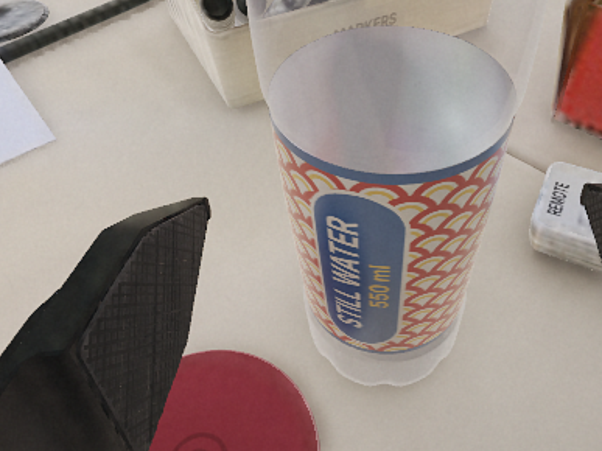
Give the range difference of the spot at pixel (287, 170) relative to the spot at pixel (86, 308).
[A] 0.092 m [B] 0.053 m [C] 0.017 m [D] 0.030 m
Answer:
B
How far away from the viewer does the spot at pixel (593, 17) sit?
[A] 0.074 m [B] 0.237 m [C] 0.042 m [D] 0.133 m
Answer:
B
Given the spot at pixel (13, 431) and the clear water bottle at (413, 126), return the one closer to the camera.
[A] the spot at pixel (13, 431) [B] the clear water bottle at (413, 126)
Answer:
A
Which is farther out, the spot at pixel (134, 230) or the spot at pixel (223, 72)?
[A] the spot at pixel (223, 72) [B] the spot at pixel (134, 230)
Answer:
A
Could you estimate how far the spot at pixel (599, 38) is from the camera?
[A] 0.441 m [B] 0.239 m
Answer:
B
